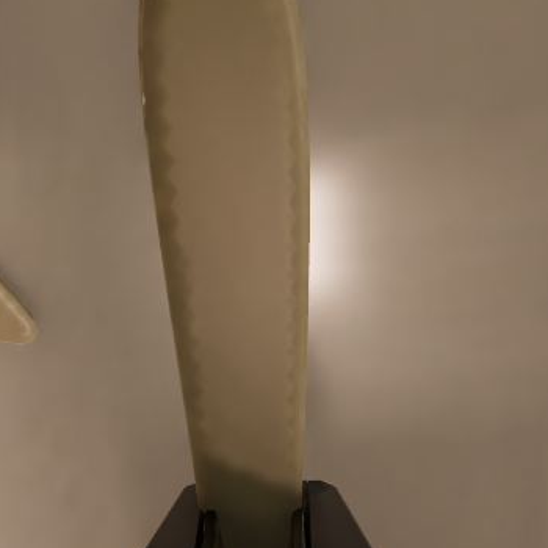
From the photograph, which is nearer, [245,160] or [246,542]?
[245,160]

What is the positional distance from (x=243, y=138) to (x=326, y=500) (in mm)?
43

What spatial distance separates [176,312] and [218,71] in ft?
0.074

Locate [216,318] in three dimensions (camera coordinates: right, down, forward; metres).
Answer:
(-0.005, 0.004, 0.077)

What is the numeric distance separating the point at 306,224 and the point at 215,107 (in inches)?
0.51

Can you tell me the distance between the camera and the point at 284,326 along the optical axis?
0.077m

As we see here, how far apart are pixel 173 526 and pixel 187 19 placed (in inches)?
1.95

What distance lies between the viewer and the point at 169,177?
0.070 meters

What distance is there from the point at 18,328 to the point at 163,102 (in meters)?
0.085

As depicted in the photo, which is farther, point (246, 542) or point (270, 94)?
point (246, 542)

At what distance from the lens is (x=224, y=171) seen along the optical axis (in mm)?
69

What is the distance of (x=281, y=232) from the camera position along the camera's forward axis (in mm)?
72

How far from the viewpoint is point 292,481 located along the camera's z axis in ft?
0.284

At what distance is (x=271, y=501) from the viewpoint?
88 millimetres

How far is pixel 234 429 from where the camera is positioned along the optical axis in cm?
8.3

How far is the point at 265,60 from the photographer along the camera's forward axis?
65 millimetres

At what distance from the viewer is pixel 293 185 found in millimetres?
70

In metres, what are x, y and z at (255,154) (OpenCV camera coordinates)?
(-0.001, -0.010, 0.069)

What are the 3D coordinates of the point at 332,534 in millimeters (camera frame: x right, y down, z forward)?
(6, 25, 83)
